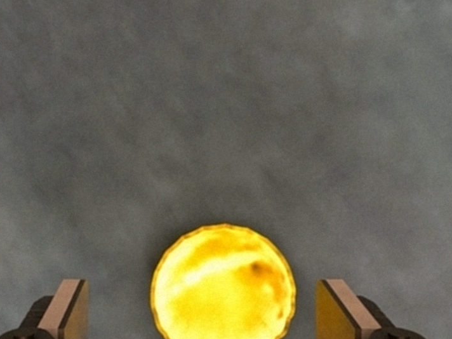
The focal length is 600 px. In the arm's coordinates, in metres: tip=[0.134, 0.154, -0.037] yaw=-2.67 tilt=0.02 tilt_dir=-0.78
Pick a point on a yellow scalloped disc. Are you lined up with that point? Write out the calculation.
Yellow scalloped disc: pixel (249, 315)
Where the gripper would land: (198, 271)
Offset right in the picture ≈ 0.018 m
Offset up in the picture ≈ -0.015 m
Picture right, in the arm's axes = (cos(yaw), sin(yaw)) = (cos(-2.67), sin(-2.67)) = (-0.891, -0.454)
Picture up, in the arm's axes = (-sin(yaw), cos(yaw)) = (0.454, -0.891)
Move = offset right × picture right + offset up × picture up = 0.018 × (-0.891, -0.454) + (-0.015) × (0.454, -0.891) = (-0.023, 0.005) m
Target = tip + move = (0.134, 0.154) + (-0.023, 0.005) = (0.111, 0.159) m
Distance to move = √((-0.023)² + 0.005²) = 0.024 m
Lined up (within 0.02 m)? 0.024 ≥ 0.02, so no
